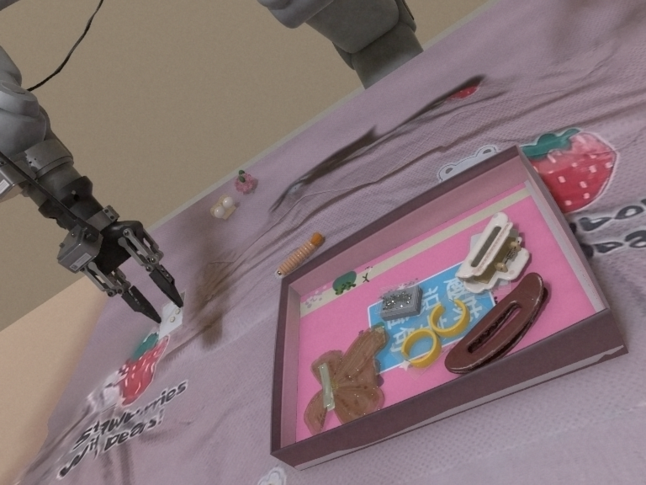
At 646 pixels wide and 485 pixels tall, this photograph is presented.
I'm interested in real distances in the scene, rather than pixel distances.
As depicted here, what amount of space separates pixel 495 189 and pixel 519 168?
0.106 ft

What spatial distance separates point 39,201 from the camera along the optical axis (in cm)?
62.3

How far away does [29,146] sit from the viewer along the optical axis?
24.50 inches

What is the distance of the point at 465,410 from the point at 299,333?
24.0 centimetres

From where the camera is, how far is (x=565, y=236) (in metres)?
0.459

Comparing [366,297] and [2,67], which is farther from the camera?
[2,67]

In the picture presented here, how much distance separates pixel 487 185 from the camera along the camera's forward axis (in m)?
0.574

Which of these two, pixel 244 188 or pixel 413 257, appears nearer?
pixel 413 257

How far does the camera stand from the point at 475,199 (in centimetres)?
58.4

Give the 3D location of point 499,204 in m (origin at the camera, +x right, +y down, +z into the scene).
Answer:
(0.189, -0.041, 0.563)

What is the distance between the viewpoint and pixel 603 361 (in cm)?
39.9

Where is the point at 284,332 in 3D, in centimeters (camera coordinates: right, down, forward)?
(-4.4, 10.3, 60.5)

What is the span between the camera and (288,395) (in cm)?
54.9

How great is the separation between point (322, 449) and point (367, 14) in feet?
3.166

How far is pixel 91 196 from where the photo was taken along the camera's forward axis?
64.2 centimetres

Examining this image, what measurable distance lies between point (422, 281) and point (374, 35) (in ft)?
2.961

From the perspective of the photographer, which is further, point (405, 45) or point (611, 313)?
point (405, 45)
